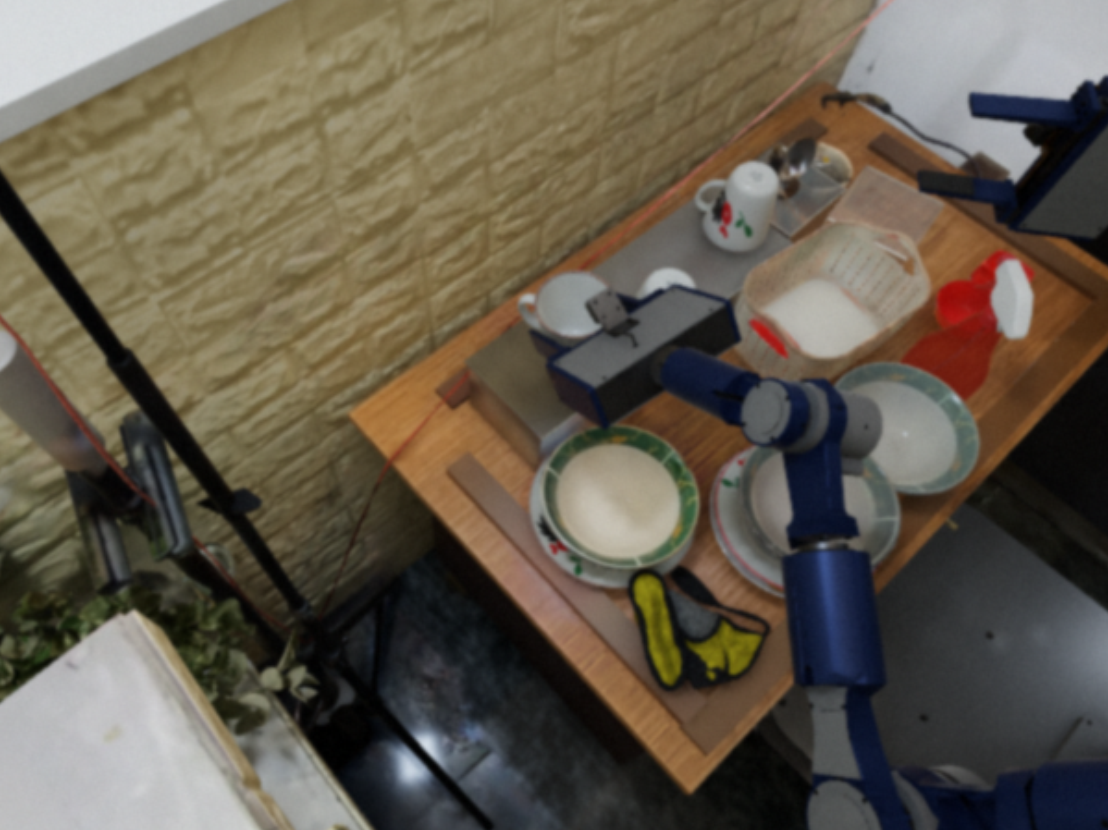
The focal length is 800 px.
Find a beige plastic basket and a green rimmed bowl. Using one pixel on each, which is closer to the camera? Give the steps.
Beige plastic basket: pixel (800, 283), depth ≈ 111.7 cm
Green rimmed bowl: pixel (594, 505), depth ≈ 95.0 cm
Depths: 95.0 < 111.7
Closer to the camera: green rimmed bowl
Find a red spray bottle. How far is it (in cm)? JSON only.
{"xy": [975, 344], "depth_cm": 91.8}
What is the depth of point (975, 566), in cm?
127.8
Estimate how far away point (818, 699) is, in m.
0.55
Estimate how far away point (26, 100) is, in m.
0.50
